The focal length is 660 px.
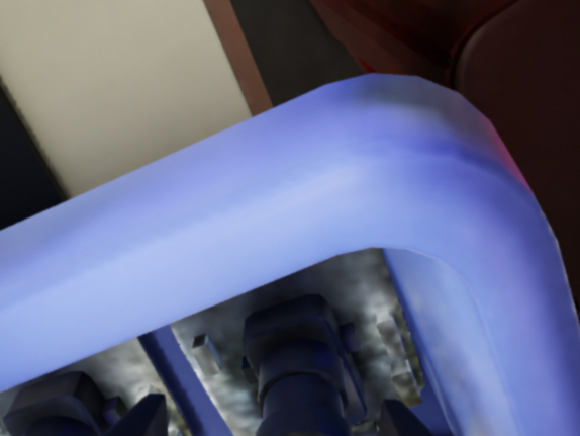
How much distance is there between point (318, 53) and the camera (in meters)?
0.860

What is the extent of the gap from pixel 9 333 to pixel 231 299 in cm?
7.2

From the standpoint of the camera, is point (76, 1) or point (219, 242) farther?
point (76, 1)

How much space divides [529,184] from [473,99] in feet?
0.222

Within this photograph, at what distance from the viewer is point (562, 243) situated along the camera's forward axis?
426mm

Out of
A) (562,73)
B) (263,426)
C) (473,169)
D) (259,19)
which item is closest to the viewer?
(473,169)

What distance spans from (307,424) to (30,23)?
8.1cm

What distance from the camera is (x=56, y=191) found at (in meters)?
0.125

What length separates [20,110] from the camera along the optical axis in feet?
0.396

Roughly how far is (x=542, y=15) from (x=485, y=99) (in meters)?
0.053

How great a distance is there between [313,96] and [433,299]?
0.033 metres

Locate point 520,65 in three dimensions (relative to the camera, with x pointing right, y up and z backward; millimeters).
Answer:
(131, 87, -377)

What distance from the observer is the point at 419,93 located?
59 mm

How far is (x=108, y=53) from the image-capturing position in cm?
11.6

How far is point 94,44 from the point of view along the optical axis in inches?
4.55

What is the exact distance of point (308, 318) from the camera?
11.9 centimetres

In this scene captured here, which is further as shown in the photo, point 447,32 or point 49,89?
point 447,32

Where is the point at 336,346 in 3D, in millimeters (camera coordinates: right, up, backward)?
(9, -23, -121)

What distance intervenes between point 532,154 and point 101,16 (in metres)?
0.338

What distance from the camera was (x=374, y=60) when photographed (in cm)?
60.4

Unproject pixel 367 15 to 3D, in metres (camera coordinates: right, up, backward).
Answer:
(0.062, 0.161, -0.530)

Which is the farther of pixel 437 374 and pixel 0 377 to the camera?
pixel 437 374

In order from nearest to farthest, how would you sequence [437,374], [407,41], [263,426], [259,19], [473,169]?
[473,169] → [263,426] → [437,374] → [407,41] → [259,19]
